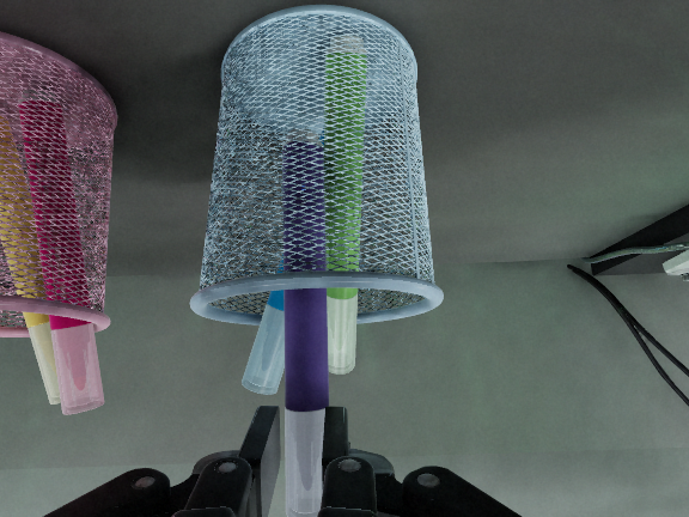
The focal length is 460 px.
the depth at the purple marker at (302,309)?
~15cm
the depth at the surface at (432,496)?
~10cm
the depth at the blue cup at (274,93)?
~20cm
